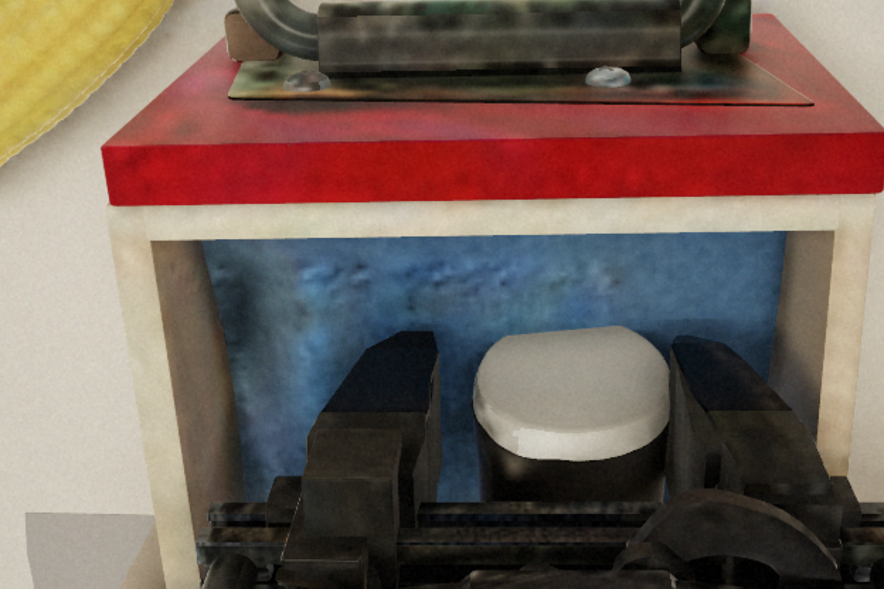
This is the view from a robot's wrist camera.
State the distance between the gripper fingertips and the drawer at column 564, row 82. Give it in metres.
0.055 m
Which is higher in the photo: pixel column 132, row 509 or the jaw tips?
The jaw tips
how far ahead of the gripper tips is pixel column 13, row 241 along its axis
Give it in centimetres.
7.3 cm
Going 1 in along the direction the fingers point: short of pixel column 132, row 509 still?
Yes
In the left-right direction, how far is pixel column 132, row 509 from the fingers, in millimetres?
Left: 104 mm
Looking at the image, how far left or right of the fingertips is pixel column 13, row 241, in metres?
Left: 0.123 m
